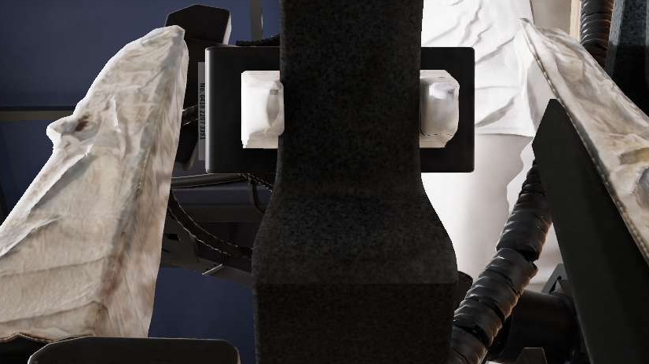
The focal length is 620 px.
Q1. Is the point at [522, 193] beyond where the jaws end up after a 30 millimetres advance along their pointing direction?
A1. yes

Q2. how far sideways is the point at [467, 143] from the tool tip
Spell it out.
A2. fifty-one millimetres to the right

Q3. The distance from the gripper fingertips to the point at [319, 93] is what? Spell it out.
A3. thirty-two millimetres

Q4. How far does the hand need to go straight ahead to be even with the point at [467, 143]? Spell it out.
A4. forty-nine millimetres

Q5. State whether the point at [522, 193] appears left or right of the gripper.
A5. right

